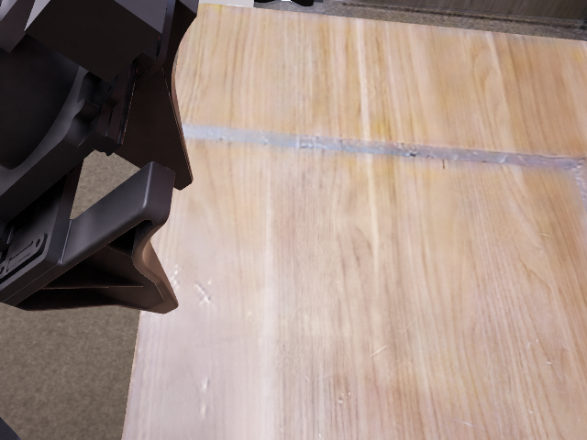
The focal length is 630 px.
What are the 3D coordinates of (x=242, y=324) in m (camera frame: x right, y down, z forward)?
(-0.045, 0.093, 0.556)

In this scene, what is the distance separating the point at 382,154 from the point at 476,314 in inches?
7.95

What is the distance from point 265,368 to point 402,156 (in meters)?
0.286

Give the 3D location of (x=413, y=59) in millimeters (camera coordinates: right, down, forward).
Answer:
(149, -200, 777)

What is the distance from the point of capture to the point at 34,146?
0.741ft

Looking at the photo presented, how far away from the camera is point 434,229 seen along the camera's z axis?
2.089ft

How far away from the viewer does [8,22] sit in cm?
20.1

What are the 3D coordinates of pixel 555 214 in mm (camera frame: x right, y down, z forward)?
(279, -6, 666)

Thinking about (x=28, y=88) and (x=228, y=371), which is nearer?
(x=28, y=88)

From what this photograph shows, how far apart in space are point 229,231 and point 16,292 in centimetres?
36.6

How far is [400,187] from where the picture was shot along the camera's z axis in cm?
66.2

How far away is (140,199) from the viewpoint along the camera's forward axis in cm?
20.1

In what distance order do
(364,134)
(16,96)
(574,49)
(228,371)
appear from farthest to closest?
(574,49)
(364,134)
(228,371)
(16,96)

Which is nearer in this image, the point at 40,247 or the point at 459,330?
the point at 40,247

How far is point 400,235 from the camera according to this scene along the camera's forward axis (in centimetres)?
62.8

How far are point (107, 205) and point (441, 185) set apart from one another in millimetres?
505

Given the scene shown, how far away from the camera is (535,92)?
2.524 feet

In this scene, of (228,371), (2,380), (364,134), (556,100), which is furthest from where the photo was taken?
(2,380)

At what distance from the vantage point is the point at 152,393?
513 millimetres

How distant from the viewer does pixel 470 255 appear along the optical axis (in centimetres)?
62.4

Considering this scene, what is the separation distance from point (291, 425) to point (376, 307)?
13.6 cm

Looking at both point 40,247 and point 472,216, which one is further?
point 472,216

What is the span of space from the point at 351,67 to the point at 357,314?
1.074 ft
